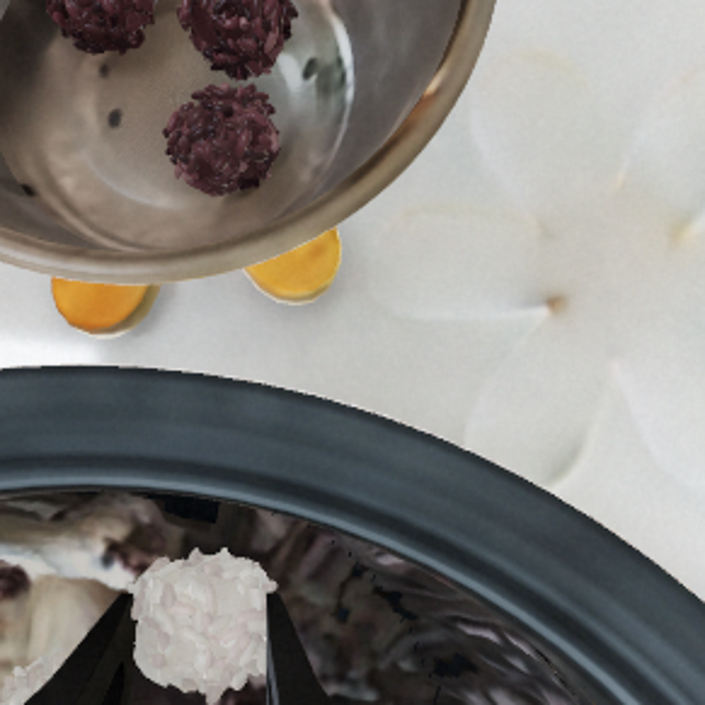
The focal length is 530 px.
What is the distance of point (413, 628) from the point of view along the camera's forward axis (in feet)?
0.581

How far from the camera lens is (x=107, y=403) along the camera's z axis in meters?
0.061

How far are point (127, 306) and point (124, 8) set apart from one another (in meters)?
0.095

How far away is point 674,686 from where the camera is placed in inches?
2.82

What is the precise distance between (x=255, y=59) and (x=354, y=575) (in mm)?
178

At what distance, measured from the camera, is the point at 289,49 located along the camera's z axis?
205 mm

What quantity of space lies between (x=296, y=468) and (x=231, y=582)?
0.227 feet

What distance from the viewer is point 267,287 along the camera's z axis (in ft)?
0.634

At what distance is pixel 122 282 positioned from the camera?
0.371 feet

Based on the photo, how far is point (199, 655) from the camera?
10.5 centimetres

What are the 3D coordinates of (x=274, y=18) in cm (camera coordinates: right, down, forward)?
(-3.0, -10.3, 17.7)

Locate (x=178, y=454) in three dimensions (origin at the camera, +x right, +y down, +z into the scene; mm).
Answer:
(-24, 14, 63)

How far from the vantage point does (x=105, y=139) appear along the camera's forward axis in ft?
0.607

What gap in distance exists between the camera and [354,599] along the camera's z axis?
0.177 meters

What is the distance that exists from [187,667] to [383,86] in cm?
17.6

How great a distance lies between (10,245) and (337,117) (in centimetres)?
12.6

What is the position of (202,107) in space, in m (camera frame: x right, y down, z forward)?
(-0.052, -0.076, 0.170)
